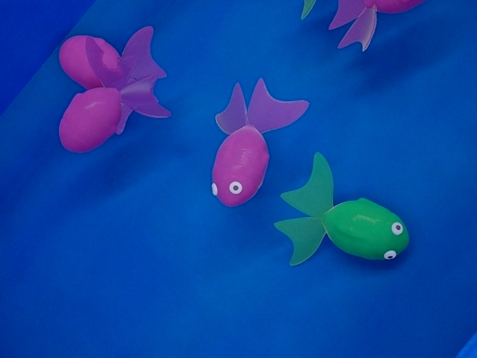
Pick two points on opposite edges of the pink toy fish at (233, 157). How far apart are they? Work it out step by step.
Physical span ≈ 3.4 cm
Endpoints: (213, 192), (271, 96)
Apparent span = √((271 − 213)² + (192 − 96)²) = 112 px
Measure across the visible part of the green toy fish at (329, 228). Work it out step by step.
Physical span ≈ 3.1 cm
Endpoints: (284, 192), (366, 258)
Apparent span = √((366 − 284)² + (258 − 192)²) = 105 px
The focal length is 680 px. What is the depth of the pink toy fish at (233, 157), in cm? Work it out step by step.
Distance = focal length × physical span ÷ apparent span = 680 × 3.4 ÷ 112 = 20.6 cm
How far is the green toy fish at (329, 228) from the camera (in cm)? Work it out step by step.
Distance = focal length × physical span ÷ apparent span = 680 × 3.1 ÷ 105 = 20.1 cm
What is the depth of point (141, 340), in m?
0.232
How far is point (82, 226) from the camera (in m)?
0.253
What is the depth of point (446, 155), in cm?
21.3
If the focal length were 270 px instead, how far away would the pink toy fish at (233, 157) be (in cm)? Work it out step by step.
Distance = focal length × physical span ÷ apparent span = 270 × 3.4 ÷ 112 = 8.2 cm
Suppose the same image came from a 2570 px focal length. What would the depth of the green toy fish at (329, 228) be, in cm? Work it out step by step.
Distance = focal length × physical span ÷ apparent span = 2570 × 3.1 ÷ 105 = 75.9 cm
